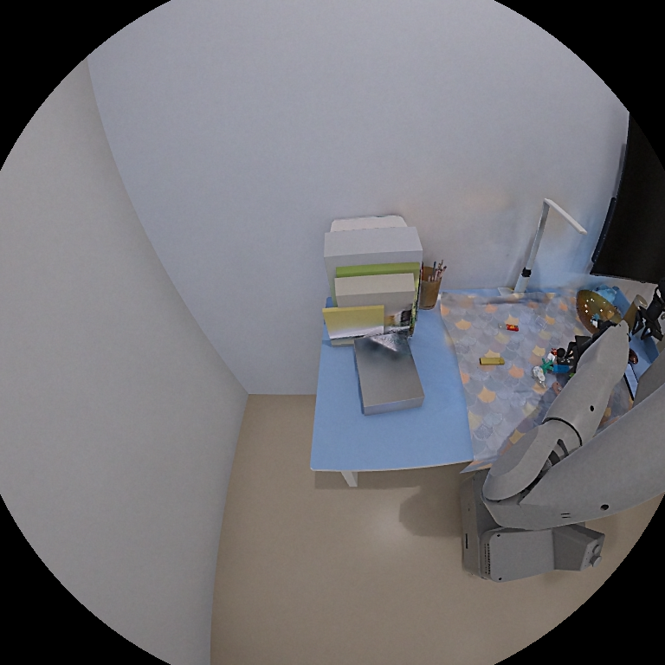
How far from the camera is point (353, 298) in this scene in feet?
1.988

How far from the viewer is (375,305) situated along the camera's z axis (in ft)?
2.048

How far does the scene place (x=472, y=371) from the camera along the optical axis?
642mm

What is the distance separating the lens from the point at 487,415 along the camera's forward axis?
54.7 centimetres

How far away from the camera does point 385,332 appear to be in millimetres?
723

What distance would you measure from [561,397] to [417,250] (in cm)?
42.9

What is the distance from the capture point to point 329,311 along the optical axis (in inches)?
25.25

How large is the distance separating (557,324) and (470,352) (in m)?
0.433

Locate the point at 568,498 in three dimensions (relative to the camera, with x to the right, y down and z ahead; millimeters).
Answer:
(256, 180, 147)

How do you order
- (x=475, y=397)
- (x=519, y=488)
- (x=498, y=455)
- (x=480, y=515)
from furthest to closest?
(x=480, y=515)
(x=475, y=397)
(x=498, y=455)
(x=519, y=488)

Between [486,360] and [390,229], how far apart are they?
456 mm

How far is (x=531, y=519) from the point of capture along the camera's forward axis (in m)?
0.189

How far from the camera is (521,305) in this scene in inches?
29.81

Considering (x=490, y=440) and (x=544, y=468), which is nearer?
(x=544, y=468)

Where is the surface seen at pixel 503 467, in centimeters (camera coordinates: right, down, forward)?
(24.4, 19.2, 27.1)

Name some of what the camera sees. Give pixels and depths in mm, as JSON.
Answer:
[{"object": "cream book", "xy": [358, 295], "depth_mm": 598}, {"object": "file", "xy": [365, 221], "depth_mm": 650}, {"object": "green book", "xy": [374, 267], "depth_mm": 578}, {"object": "thick book", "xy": [393, 363], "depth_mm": 646}]

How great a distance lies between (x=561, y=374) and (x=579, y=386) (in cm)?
41.5

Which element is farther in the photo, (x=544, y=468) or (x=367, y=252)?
(x=367, y=252)
